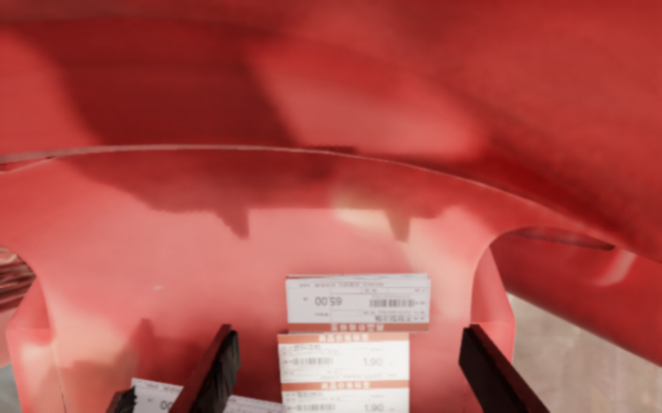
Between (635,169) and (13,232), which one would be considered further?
(13,232)

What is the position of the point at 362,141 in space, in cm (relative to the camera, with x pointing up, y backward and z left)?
(1.9, -8.4, -0.9)

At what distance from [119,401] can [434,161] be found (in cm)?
20.7

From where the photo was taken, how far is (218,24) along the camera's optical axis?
65 mm

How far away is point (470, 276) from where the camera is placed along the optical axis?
0.196 metres

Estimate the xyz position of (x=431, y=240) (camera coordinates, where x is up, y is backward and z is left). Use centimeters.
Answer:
(-2.2, -19.1, -6.6)

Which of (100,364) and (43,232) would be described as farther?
(100,364)

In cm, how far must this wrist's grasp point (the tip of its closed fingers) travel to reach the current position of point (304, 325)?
7.8

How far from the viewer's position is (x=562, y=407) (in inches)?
42.06

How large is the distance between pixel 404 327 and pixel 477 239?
0.074 metres

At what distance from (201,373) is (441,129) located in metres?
0.109

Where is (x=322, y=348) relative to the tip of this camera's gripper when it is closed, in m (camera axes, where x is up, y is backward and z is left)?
(-0.042, -0.083, 0.015)

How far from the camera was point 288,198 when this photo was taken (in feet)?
0.617

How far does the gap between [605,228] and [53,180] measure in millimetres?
233

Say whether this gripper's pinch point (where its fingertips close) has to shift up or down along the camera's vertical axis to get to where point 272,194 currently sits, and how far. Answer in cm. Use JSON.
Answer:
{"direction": "up", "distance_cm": 6.7}

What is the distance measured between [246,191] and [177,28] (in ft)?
0.409

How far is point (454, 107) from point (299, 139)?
4.2 cm

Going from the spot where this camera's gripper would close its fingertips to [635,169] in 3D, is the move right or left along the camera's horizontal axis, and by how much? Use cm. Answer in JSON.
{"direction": "right", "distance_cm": 5.8}

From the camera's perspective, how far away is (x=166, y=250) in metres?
0.197

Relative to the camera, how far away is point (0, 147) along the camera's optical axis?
8.4 cm

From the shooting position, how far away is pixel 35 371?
20.7 centimetres

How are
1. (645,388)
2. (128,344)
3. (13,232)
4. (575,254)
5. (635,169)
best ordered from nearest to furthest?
(635,169)
(13,232)
(128,344)
(575,254)
(645,388)

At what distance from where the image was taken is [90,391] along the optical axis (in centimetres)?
21.2

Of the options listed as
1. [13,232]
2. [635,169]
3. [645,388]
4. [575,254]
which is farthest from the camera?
[645,388]

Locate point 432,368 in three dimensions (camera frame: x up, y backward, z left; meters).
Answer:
(-0.118, -0.213, -0.074)

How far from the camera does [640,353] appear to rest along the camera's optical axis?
19.7 centimetres

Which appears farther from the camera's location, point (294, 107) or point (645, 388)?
point (645, 388)
